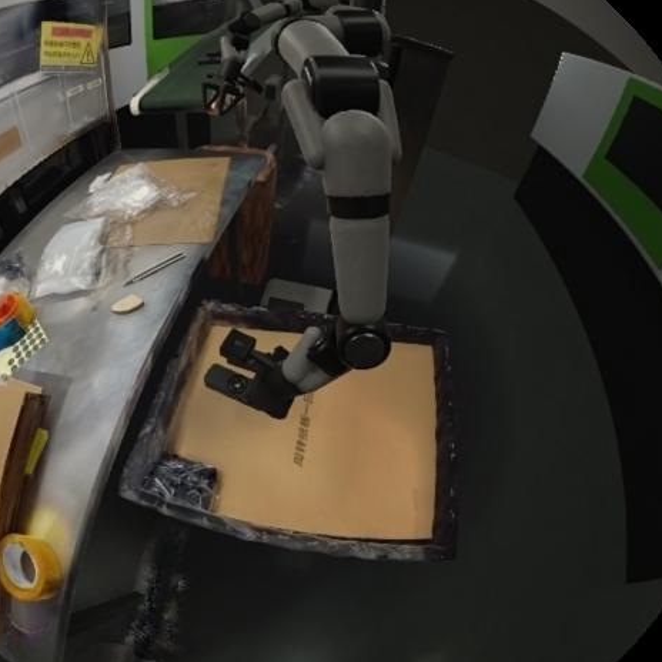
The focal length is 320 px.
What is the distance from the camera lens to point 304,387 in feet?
1.407

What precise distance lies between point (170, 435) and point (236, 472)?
152mm

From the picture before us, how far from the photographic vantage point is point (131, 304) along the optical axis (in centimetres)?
55.7

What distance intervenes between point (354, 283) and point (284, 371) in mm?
169

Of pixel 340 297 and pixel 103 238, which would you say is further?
pixel 103 238

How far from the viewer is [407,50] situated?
45.0 centimetres

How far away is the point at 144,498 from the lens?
1.344ft

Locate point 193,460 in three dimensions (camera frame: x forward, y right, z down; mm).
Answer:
(527, -257, 247)

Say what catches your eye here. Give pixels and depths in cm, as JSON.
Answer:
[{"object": "brown cardboard sheet", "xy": [177, 170], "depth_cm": 92.8}, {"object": "open box", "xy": [220, 310], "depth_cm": 71.1}]

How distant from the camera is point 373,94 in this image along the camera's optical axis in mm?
244

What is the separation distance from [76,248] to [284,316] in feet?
1.877

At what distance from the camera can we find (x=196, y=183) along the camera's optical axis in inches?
34.82

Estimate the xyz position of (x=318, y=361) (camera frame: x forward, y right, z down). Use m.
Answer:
(0.405, -0.015, 0.039)

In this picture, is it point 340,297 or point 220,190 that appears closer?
point 340,297

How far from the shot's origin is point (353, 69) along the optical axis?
0.229m

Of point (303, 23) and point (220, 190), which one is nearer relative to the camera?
point (303, 23)

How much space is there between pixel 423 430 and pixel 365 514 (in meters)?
0.226

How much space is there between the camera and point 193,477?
49.3 cm
